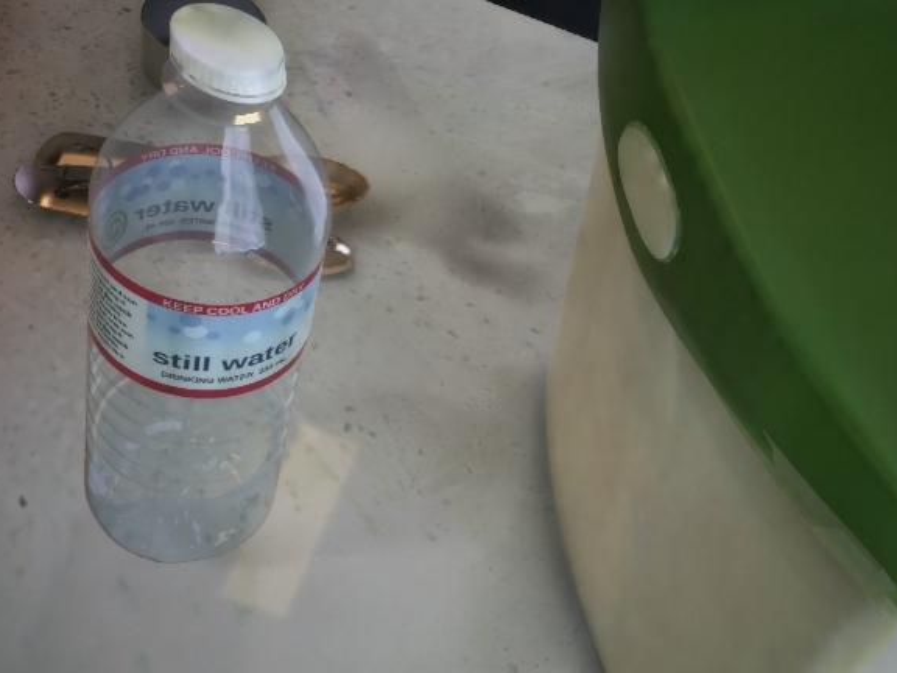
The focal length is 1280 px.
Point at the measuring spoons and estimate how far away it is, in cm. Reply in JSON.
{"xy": [58, 148], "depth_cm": 53.5}
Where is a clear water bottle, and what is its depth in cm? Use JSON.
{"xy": [223, 186], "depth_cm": 32.1}
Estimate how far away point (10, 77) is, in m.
0.57
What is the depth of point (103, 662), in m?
0.41
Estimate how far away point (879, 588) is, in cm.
26.5
